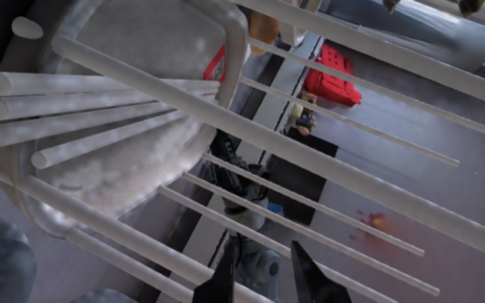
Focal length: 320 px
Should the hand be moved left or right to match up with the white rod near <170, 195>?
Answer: I'd say left.
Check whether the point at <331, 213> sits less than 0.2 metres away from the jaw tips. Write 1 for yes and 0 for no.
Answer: 0
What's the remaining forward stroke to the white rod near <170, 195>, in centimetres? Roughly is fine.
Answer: 24 centimetres ahead.
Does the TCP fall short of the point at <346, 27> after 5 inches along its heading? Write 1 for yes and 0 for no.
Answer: 0
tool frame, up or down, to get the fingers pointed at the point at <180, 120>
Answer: In the end effector's frame, pointing straight at the point at <180, 120> requires the gripper to move down.
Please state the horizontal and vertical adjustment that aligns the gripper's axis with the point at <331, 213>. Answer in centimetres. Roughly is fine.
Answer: Aligning the claw with the point at <331, 213> in the gripper frame takes 13 centimetres to the right and 19 centimetres down.
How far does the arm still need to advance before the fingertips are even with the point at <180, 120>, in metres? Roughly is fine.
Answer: 0.32 metres in the pointing direction.
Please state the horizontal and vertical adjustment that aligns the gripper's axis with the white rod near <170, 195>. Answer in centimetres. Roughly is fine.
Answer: Move 10 centimetres to the left and 11 centimetres down.
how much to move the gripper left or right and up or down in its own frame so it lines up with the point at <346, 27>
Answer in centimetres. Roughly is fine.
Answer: To center the point at <346, 27> on the tool axis, the gripper moves 5 centimetres to the right and 9 centimetres up.
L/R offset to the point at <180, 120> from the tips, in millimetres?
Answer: Around 95 millimetres to the left.
